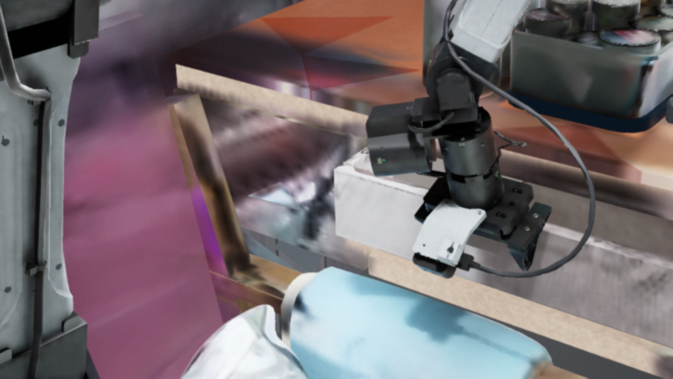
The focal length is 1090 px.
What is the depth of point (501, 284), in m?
1.266
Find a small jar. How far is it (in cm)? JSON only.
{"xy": [610, 6], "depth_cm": 132.9}
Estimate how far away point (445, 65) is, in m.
1.064
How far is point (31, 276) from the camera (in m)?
0.608
